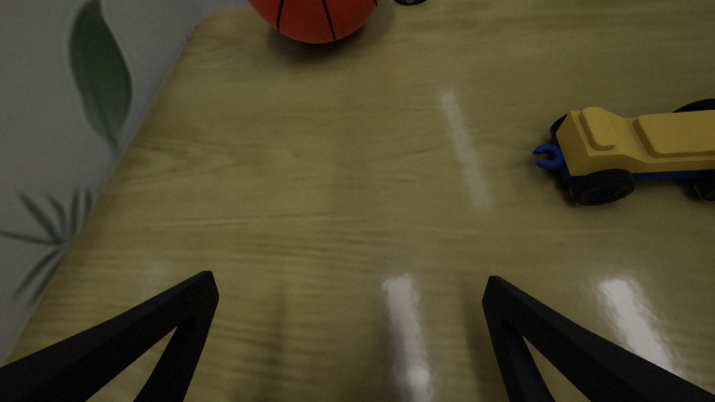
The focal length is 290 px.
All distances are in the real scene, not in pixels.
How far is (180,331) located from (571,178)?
19.8 centimetres

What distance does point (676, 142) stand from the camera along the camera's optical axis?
147 millimetres

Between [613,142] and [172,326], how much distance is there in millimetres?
198

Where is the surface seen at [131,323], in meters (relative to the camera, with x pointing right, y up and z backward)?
(-0.054, -0.029, -0.069)

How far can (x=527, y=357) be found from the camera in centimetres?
8.9

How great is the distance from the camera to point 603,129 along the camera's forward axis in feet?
0.481

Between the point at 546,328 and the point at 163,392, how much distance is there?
0.106 meters

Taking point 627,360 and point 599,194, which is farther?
point 599,194

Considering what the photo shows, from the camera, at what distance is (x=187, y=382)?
9.2cm

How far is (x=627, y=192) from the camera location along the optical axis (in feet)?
0.510

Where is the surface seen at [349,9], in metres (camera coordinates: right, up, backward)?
(-0.006, 0.149, -0.226)

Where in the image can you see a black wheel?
(614,183)

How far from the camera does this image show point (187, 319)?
9.5cm

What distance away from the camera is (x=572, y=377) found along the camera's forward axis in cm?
6.5

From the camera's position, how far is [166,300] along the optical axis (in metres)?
0.081

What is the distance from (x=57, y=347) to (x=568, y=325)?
0.114 m

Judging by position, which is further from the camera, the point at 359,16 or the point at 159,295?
the point at 359,16

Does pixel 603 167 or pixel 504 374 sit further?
pixel 603 167
